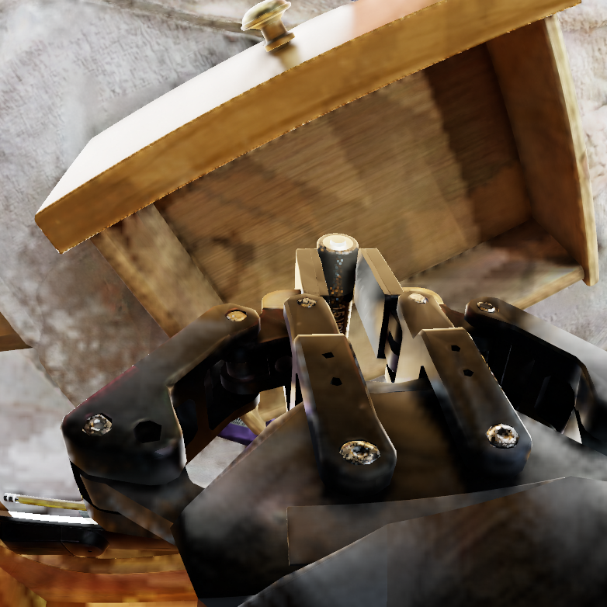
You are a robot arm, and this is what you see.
Q1. the point at [234, 481] further from lens than the point at [324, 111]
A1. No

Q2. Kindly provide the distance between the point at [234, 481] and the point at [345, 33].
A2. 13.6 centimeters

Q3. I want to know how far the point at [278, 78] is from the point at [324, 111].
A3. 1.8 centimeters

Q4. Camera-to-point at [452, 414] range?
A4. 8.7 centimeters

Q5. how far apart the point at [244, 232] and the point at [452, 414]
A5. 17.4 centimeters

Q6. Is the point at [345, 33] further back in the scene than the point at [244, 232]?
A6. No

Q7. Depth-wise, how much farther is the point at [278, 78] than the point at [130, 372]?
A7. 4.0 centimeters

